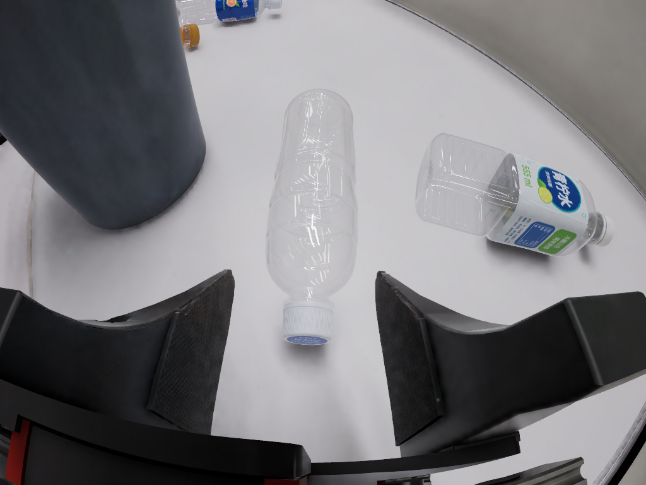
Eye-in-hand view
Prompt: How much farther away does pixel column 111, row 27 sit than pixel column 477, row 460?
Options: 13.8cm | 7.1cm
Response: 7.1cm

Prompt: How much farther away does pixel column 32, row 199 sit than pixel column 458, row 334?
Options: 8.7cm | 22.1cm | 13.9cm
Response: 22.1cm

Prompt: How much farther away does pixel column 103, row 187 sit than pixel column 205, row 300?
Options: 10.5cm | 29.9cm | 17.7cm
Response: 10.5cm

